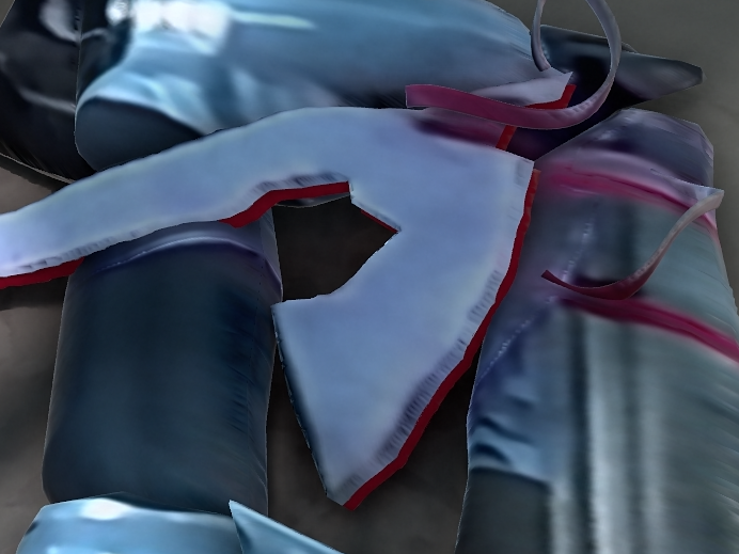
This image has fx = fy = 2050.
the point at (688,317) compared to the point at (672,3), nearer:
the point at (688,317)
camera-to-point at (720,123) distance:
457 millimetres
real distance the point at (624,53) to the point at (720,123):
30 millimetres
depth reading for the point at (305,72):
424 millimetres
